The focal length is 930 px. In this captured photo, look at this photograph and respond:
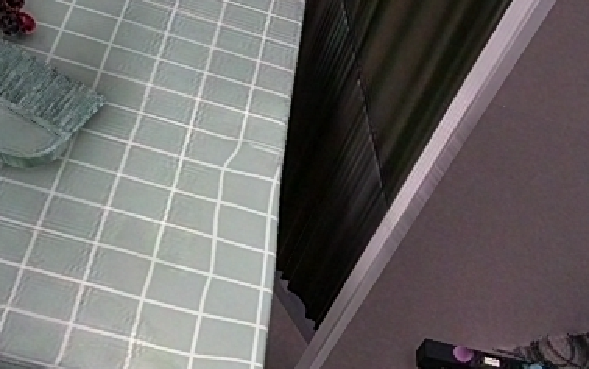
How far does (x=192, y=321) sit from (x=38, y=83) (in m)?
0.270

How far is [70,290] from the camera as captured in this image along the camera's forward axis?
73.1cm

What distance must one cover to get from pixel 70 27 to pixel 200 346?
36.5 centimetres

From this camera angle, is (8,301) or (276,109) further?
(276,109)

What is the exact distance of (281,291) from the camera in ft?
4.982

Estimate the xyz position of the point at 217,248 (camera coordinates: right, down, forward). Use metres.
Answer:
(-0.066, 0.055, 0.794)

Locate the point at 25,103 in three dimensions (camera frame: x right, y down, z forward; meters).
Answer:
(-0.239, -0.072, 0.831)

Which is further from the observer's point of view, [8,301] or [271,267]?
[271,267]

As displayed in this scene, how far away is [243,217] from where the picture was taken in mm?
823

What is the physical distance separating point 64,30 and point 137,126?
135 mm

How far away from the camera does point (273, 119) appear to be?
909mm

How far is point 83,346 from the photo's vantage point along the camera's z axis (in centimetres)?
70.4

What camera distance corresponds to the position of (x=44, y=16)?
0.913 m

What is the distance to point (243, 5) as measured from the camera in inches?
39.55

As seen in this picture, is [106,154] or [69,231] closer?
[69,231]

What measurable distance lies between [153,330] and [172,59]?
308mm

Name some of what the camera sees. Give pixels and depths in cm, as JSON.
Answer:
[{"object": "green hand brush", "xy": [14, 134], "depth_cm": 79.5}]

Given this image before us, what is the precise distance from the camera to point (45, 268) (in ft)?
2.419
